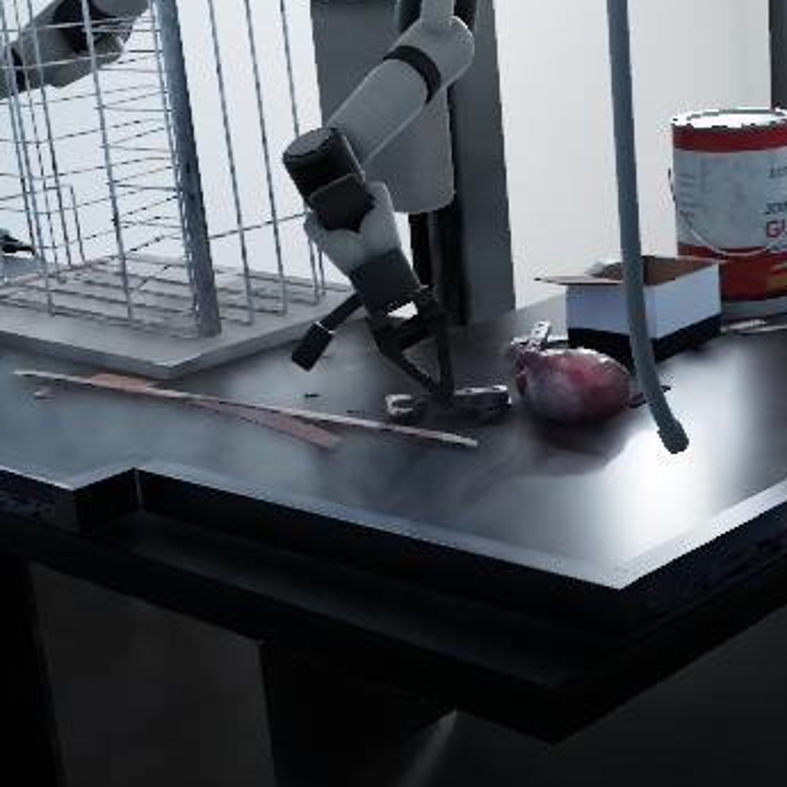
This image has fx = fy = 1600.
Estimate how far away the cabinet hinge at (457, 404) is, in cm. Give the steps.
True span ≈ 11.5 cm
Endpoints: (387, 410), (510, 400)
Span in pixels = √((510 - 387)² + (410 - 400)²) = 123 px
Depth = focal length × true span / span in pixels = 1600 × 11.5 / 123 = 149.6 cm
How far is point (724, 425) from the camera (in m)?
1.433
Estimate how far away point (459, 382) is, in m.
1.603
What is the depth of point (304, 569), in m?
1.171
